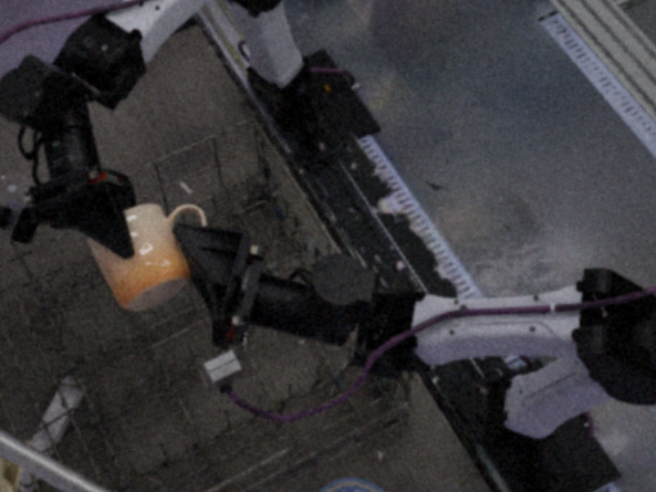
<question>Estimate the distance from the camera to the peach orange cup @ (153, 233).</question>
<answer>That's 3.8 ft.</answer>
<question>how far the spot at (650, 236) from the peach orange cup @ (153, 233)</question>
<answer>It's about 2.5 ft.</answer>
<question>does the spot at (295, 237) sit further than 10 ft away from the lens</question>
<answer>no</answer>
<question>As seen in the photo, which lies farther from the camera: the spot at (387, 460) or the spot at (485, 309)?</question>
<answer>The more distant is the spot at (387, 460).</answer>
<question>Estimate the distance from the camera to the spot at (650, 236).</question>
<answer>About 5.2 ft from the camera.</answer>
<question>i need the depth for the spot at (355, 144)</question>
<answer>Its depth is about 5.4 ft.</answer>
